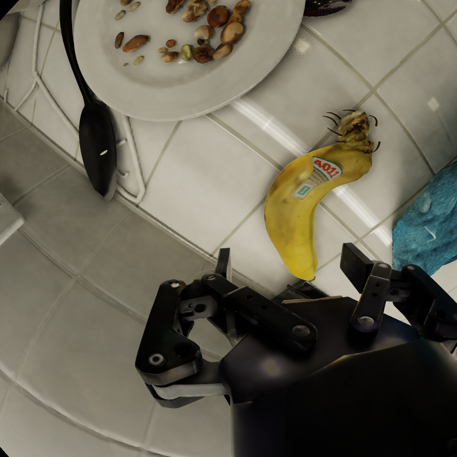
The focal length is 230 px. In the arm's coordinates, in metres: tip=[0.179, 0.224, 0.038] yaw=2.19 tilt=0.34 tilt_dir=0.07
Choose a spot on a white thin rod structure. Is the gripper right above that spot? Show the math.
White thin rod structure: at (44, 88)
Where the gripper would land: (286, 223)
Offset right in the image ≈ -0.292 m
Offset up in the image ≈ 0.168 m
Image right, in the arm's axes = (cos(yaw), sin(yaw)) = (cos(2.19), sin(2.19)) = (-0.580, 0.814)
Image up, in the arm's axes = (-sin(yaw), cos(yaw)) = (-0.814, -0.580)
Move = offset right · image right + offset up · image up = -0.292 · (-0.580, 0.814) + 0.168 · (-0.814, -0.580) = (0.033, -0.335) m
Target = tip + move = (0.179, 0.224) + (0.033, -0.335) = (0.212, -0.111) m
Distance to move = √(0.033² + (-0.335)²) = 0.337 m
Lined up (within 0.02 m)? 0.337 ≥ 0.02, so no
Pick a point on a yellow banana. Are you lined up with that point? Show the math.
Yellow banana: at (286, 195)
Where the gripper would land: (286, 223)
Offset right in the image ≈ -0.001 m
Offset up in the image ≈ 0.026 m
Image right, in the arm's axes = (cos(yaw), sin(yaw)) = (cos(2.19), sin(2.19)) = (-0.580, 0.814)
Image up, in the arm's axes = (-sin(yaw), cos(yaw)) = (-0.814, -0.580)
Move = offset right · image right + offset up · image up = -0.001 · (-0.580, 0.814) + 0.026 · (-0.814, -0.580) = (-0.021, -0.016) m
Target = tip + move = (0.179, 0.224) + (-0.021, -0.016) = (0.158, 0.208) m
Distance to move = √((-0.021)² + (-0.016)²) = 0.026 m
Lined up (within 0.02 m)? 0.026 ≥ 0.02, so no
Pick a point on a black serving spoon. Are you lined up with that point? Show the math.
Black serving spoon: at (100, 168)
Where the gripper would land: (286, 223)
Offset right in the image ≈ -0.209 m
Offset up in the image ≈ 0.047 m
Image right, in the arm's axes = (cos(yaw), sin(yaw)) = (cos(2.19), sin(2.19)) = (-0.580, 0.814)
Image up, in the arm's axes = (-sin(yaw), cos(yaw)) = (-0.814, -0.580)
Move = offset right · image right + offset up · image up = -0.209 · (-0.580, 0.814) + 0.047 · (-0.814, -0.580) = (0.083, -0.197) m
Target = tip + move = (0.179, 0.224) + (0.083, -0.197) = (0.262, 0.027) m
Distance to move = √(0.083² + (-0.197)²) = 0.214 m
Lined up (within 0.02 m)? 0.214 ≥ 0.02, so no
